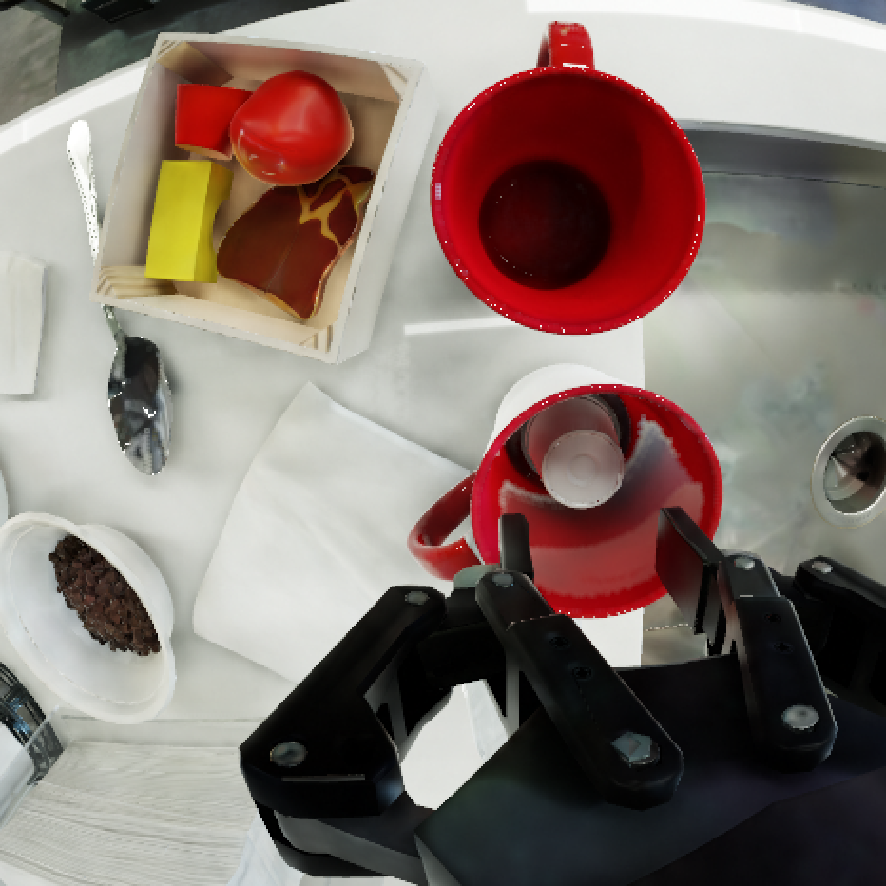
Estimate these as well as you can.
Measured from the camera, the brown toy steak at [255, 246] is 25 centimetres away.
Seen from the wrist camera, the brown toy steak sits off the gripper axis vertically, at 10 centimetres up.
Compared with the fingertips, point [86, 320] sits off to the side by 27 centimetres left.
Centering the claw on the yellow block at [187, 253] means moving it 17 centimetres left and 10 centimetres up.
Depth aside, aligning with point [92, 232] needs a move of 26 centimetres left and 12 centimetres up.
